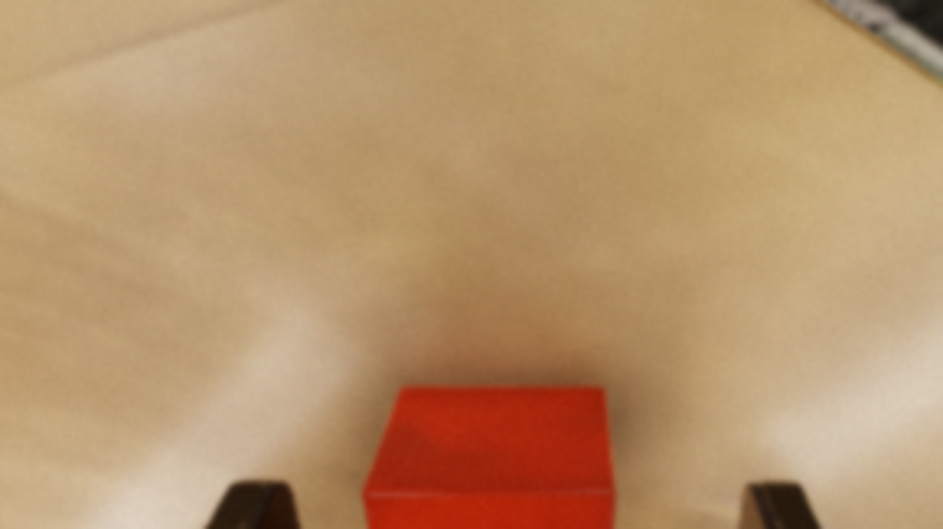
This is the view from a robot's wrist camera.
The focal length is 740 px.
**Where is the surface at 902,334 vertically relative to where my hand is pointing, in the wrist camera image in metres?**
0.022 m up

**Is the surface at 902,334 left or right of the robot hand?**
right

**What forward distance along the gripper's axis separates the fingertips from the surface at 902,334 in metres?**
0.015 m

